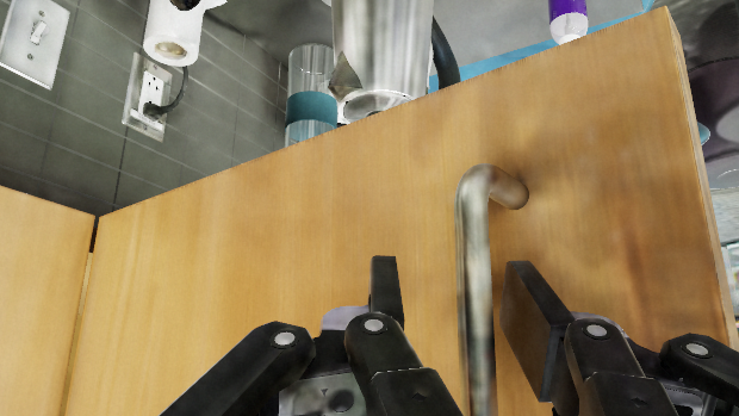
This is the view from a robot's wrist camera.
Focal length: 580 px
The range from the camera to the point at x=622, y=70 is 18 cm.
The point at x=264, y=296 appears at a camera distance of 25 cm.
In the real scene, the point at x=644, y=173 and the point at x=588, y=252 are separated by 3 cm, point to point.
